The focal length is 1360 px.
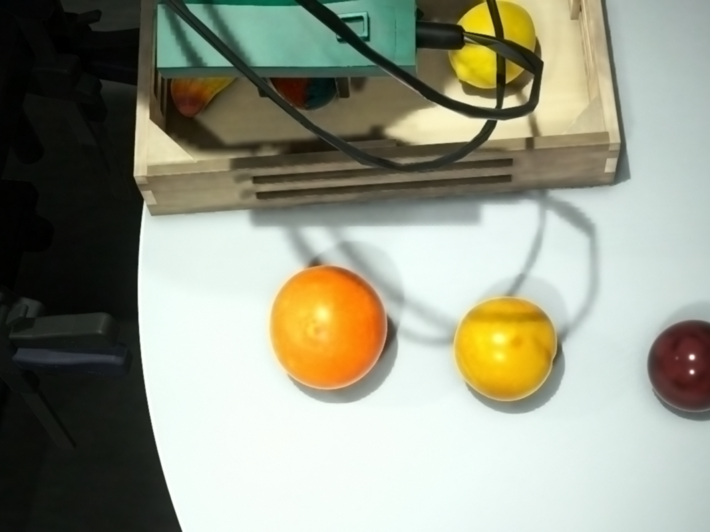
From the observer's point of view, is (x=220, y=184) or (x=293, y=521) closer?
(x=293, y=521)

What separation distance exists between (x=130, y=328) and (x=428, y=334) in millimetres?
900

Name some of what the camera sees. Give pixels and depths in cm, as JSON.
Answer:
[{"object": "yellow round fruit", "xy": [508, 340], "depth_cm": 77.1}, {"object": "dark red plum toy", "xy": [706, 351], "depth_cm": 76.8}, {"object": "orange fruit toy", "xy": [318, 321], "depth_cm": 77.4}]

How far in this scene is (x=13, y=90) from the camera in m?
0.950

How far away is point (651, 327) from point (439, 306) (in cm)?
13.0

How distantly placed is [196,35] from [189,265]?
0.713 feet

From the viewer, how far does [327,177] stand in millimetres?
852

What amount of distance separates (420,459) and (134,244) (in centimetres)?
98.9

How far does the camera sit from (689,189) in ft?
2.844

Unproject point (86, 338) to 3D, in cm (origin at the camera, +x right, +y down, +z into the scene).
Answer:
(-17.4, 4.7, 88.5)

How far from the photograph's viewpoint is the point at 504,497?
78.8 cm

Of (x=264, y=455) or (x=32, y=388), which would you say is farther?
(x=32, y=388)

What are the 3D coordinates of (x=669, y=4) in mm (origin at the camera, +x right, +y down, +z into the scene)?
(216, -179, 930)

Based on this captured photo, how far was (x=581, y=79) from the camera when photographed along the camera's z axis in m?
0.902

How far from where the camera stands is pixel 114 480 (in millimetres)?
1592

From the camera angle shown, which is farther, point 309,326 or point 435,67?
point 435,67

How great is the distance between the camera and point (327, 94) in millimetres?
864

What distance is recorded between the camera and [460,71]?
0.879 meters
